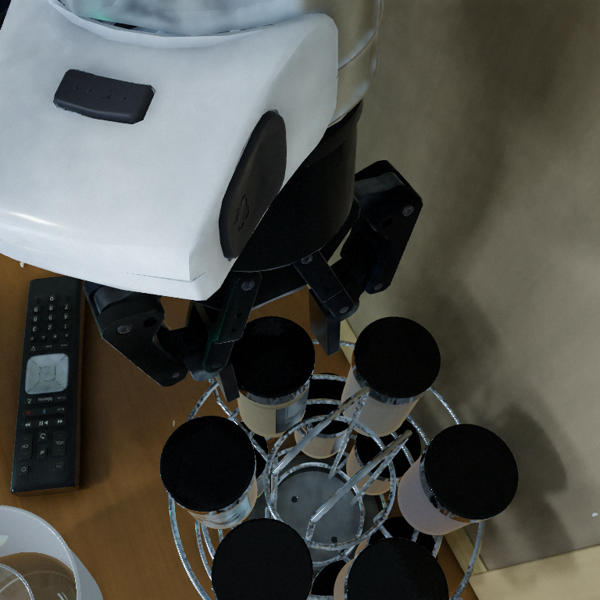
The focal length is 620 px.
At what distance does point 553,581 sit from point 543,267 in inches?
8.03

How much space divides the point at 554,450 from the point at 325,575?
16.5cm

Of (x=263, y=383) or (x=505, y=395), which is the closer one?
(x=263, y=383)

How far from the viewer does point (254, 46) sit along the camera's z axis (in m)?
0.130

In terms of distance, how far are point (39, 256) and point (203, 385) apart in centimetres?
43.4

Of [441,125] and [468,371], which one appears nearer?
[441,125]

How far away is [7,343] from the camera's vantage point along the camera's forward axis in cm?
56.4

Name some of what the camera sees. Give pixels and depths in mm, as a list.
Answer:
- black remote [43,405]: 514 mm
- metal spice rack [330,516]: 499 mm

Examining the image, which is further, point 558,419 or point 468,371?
point 468,371

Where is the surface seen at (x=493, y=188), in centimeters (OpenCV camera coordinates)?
(9.1, -5.2, 29.3)

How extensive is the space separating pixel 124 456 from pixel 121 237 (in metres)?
0.444

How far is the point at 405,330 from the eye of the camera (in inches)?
12.90

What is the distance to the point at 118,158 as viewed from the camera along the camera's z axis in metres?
0.123

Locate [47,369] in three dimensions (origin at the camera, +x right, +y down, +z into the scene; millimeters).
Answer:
(-214, 59, 527)

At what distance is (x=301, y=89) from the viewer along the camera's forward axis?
13.8 cm

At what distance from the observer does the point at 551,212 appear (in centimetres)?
26.3

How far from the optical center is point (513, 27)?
9.68 inches

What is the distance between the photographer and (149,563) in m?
0.488
